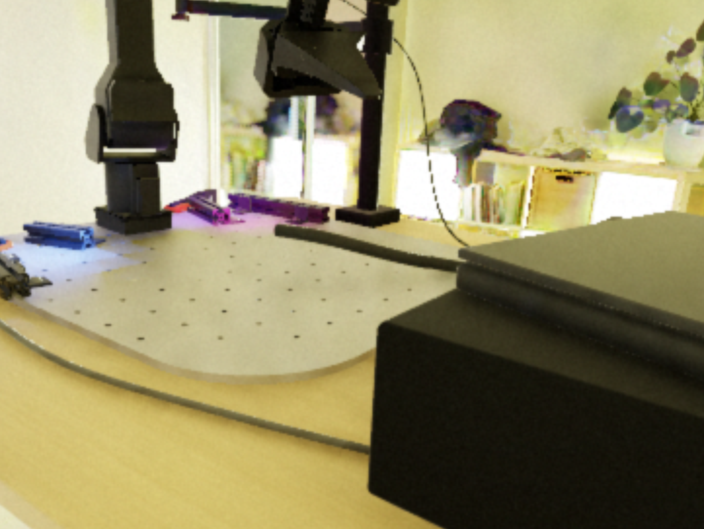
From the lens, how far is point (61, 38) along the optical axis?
1466 millimetres

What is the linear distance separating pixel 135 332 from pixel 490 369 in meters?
0.30

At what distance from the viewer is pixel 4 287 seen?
0.53 m

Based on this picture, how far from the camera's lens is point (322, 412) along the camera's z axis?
384 mm

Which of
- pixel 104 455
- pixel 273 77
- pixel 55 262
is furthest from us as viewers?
pixel 55 262

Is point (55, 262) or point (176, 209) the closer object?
point (55, 262)

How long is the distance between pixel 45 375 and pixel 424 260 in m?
0.35

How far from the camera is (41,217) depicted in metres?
1.48

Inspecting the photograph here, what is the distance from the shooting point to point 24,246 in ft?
2.21

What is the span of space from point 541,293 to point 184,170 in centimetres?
179.1

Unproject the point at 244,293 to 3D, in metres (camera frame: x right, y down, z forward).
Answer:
(-0.092, 0.026, 0.565)

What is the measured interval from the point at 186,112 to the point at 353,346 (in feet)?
5.31

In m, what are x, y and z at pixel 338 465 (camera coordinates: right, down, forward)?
(-0.007, 0.103, 0.332)

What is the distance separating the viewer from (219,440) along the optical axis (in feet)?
1.15

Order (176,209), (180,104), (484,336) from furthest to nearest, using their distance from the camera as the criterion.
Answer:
(180,104) → (176,209) → (484,336)

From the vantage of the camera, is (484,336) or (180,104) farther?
(180,104)

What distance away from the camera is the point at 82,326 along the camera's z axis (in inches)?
18.86

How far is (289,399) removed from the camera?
1.308 feet

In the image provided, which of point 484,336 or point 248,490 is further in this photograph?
point 248,490

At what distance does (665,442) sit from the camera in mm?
216

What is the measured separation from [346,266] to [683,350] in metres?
0.44

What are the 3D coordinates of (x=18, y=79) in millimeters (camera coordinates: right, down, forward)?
(-677, -375, 1378)

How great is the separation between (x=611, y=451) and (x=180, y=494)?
194 mm
